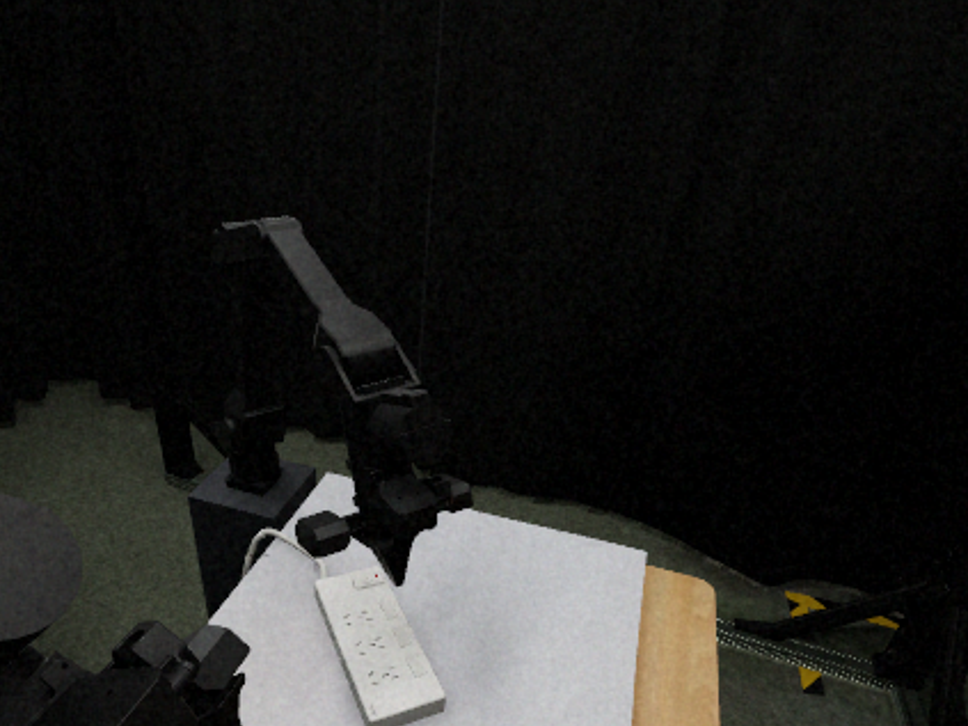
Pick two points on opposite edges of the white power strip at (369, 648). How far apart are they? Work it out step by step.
True size ≈ 9.3 cm
Opposite edges: (339, 661), (414, 631)
Size in pixels = √((414 - 339)² + (661 - 631)²) = 81 px
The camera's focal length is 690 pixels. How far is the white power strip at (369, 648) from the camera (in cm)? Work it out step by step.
Depth = focal length × true size / size in pixels = 690 × 9.3 / 81 = 79.2 cm
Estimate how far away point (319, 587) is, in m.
0.85
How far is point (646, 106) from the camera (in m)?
1.54
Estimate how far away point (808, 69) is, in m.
1.39
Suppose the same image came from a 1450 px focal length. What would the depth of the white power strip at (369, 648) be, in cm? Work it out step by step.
Depth = focal length × true size / size in pixels = 1450 × 9.3 / 81 = 166.5 cm
